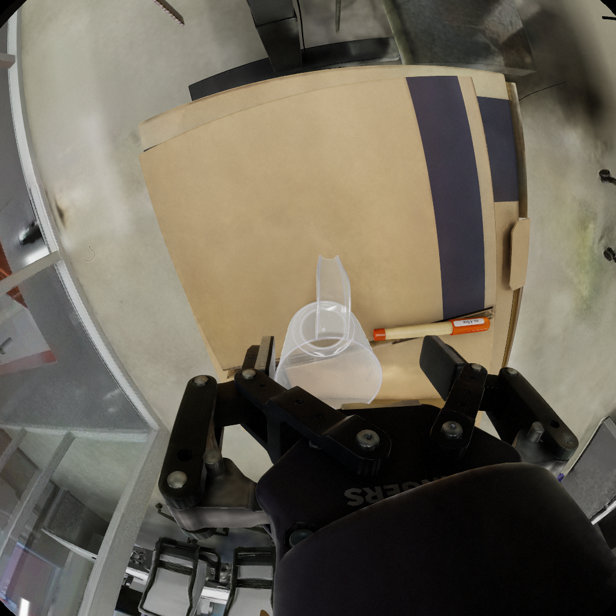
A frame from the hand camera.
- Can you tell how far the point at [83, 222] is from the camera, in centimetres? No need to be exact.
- That's 91 cm.
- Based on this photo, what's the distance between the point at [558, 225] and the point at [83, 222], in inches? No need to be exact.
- I get 78 in.
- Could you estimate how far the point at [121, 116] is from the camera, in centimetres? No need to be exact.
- The depth is 74 cm.
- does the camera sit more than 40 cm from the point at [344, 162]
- no
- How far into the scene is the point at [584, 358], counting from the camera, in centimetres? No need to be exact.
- Its depth is about 121 cm.
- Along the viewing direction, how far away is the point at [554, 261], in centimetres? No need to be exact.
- 96 cm, roughly.
